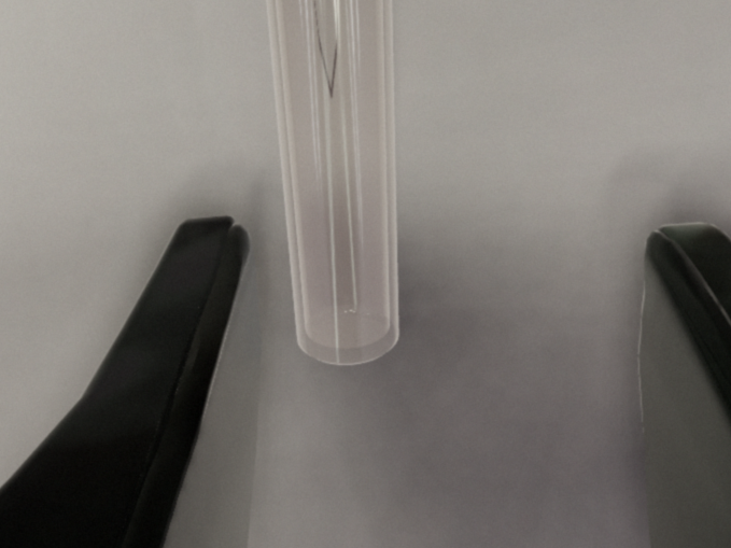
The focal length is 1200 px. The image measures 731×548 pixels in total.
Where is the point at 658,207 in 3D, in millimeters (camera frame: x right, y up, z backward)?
(27, 6, -110)

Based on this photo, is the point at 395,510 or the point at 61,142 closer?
the point at 61,142

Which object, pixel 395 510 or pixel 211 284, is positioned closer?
pixel 211 284

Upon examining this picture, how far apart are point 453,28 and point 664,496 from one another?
0.042 m

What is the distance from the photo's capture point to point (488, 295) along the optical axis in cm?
11.3

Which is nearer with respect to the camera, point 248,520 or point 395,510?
point 248,520

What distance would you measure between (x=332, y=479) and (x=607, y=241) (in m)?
0.037

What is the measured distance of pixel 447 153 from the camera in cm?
10.6

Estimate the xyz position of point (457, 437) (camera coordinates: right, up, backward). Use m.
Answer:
(0.009, -0.017, -0.121)

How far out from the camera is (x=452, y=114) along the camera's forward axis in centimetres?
10.4

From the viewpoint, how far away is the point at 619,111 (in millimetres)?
105

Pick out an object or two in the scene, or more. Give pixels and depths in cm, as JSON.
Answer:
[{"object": "clear pen cap", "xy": [331, 51], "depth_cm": 9.0}]

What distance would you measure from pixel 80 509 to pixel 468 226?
0.178ft

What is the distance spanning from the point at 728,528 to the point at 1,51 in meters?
0.066

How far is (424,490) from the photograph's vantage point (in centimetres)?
12.4

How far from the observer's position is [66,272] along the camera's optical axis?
4.24 inches

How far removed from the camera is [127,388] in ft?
0.242

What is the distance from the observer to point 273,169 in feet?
0.344
